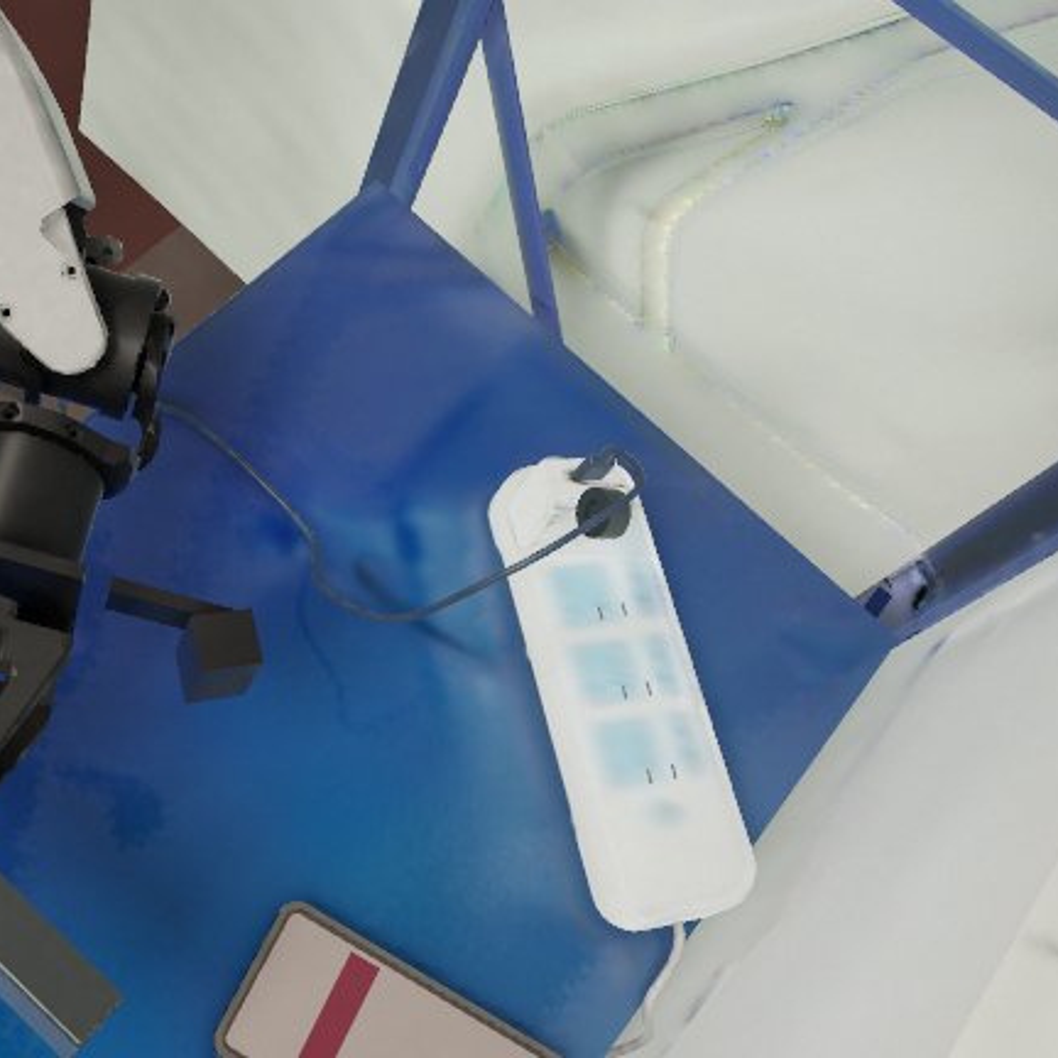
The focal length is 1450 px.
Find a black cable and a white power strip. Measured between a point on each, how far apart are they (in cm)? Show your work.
Black cable: at (613, 513), depth ≈ 63.1 cm
White power strip: at (664, 765), depth ≈ 70.9 cm
Difference across the image ≈ 12.9 cm
Depth difference = 70.9 - 63.1 = 7.8 cm
Straight-line distance = √(difference across the image² + depth difference²) = √(12.9² + 7.8²) = 15.1 cm
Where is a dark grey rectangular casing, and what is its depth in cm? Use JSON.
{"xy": [3, 980], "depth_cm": 47.9}
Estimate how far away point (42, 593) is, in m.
0.529
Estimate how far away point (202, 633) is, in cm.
54.2
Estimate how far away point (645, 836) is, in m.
0.692
